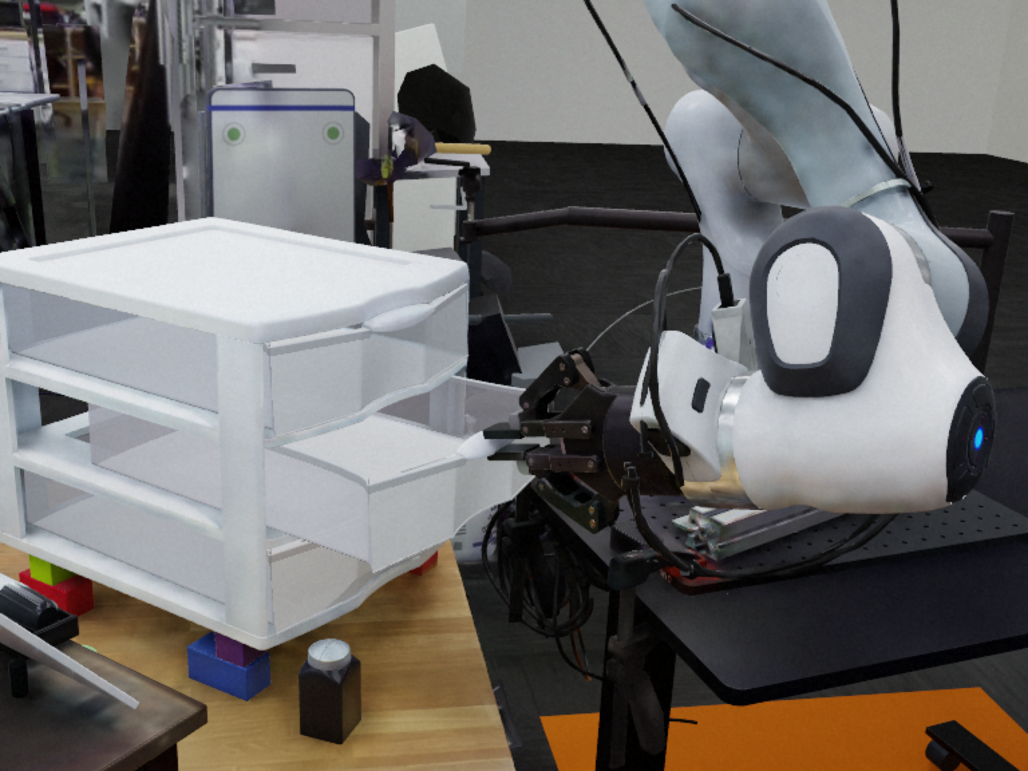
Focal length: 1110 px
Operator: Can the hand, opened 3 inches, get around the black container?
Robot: yes
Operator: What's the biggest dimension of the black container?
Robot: 3.0 inches
